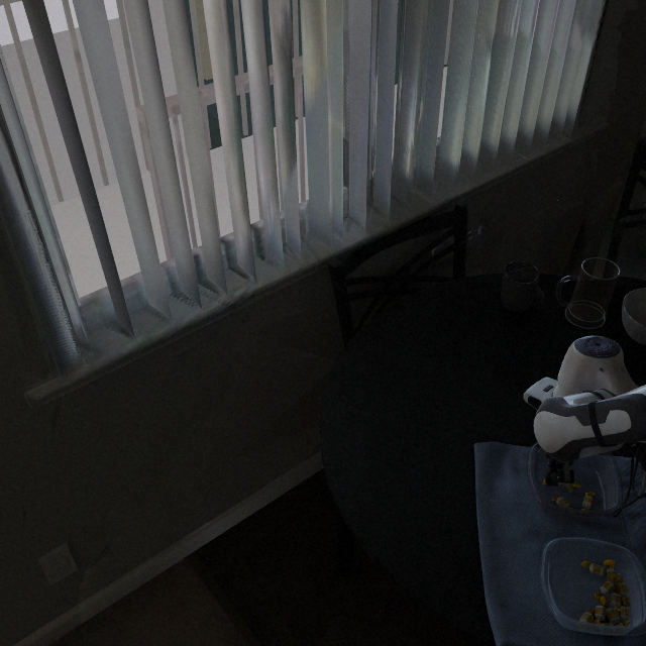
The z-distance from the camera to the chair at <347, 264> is 1.79 metres.
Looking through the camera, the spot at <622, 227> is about 2.35 metres away.
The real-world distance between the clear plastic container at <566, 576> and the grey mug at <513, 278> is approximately 0.80 metres.
